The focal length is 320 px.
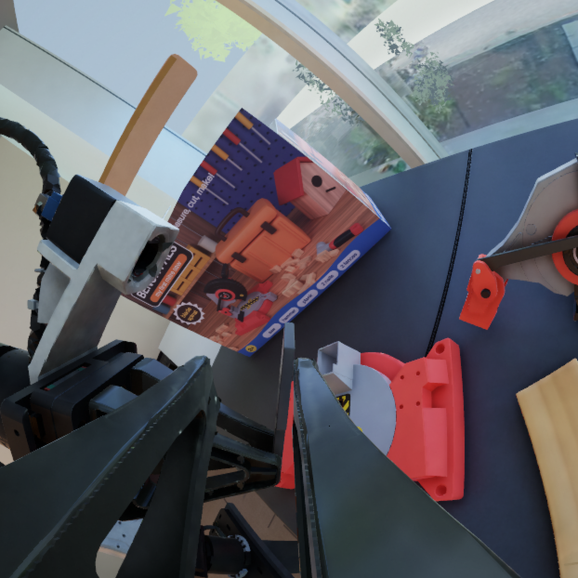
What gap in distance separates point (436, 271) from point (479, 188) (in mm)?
138

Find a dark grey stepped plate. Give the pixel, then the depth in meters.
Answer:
[285, 361], 0.113 meters

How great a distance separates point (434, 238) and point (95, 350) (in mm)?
416

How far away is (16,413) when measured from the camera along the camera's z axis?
76 mm

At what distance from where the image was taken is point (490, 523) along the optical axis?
0.618 ft

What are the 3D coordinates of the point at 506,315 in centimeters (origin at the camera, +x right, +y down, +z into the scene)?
(22.2, 3.1, 27.8)

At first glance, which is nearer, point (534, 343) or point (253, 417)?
point (534, 343)

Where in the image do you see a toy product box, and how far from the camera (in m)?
[234, 295], 0.569 m

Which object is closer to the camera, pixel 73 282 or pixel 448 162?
pixel 73 282

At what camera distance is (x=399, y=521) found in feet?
0.09

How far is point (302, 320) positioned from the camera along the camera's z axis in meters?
0.59

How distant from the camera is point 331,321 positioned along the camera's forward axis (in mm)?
517

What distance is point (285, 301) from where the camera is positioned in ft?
1.92

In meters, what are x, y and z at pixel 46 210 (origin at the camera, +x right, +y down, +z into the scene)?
(-0.108, -0.032, 0.112)

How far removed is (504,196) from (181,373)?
16.64 inches

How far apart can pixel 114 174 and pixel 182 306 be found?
0.931 ft

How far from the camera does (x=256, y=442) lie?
0.449 ft

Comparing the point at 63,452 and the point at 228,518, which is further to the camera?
the point at 228,518

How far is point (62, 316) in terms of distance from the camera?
101 millimetres
